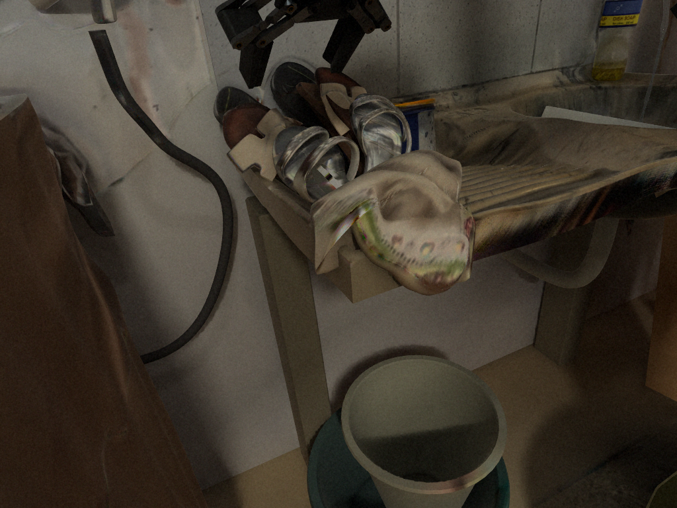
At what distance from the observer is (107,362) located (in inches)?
21.02

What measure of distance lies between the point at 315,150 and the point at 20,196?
0.312 metres

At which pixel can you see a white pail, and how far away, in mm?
(424,447), 1072 mm

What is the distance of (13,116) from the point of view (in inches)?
16.19

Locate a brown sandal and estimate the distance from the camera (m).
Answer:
(258,128), 0.592 m

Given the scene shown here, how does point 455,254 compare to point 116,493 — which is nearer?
point 455,254

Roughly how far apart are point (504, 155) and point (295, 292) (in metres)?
0.467

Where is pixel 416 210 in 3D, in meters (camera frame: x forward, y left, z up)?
(0.364, -0.068, 0.038)

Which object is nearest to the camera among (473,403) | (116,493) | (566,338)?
(116,493)

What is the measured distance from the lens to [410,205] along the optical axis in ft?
1.193

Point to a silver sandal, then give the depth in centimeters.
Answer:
(297,164), 56.8 centimeters

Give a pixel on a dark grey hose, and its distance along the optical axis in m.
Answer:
(111, 65), 0.517 m

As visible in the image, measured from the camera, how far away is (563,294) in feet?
4.191

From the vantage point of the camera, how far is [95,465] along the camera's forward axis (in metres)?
0.421

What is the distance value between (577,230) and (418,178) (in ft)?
3.284

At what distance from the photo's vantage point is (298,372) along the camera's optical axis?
0.919 metres

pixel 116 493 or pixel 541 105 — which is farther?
pixel 541 105

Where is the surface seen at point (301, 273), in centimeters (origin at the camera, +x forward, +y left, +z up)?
(81.2, 7.3, -3.8)

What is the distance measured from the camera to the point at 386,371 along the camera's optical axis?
99.8 cm

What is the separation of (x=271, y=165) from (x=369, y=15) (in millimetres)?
256

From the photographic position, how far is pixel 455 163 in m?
0.393

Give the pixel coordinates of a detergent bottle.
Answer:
[613,14]
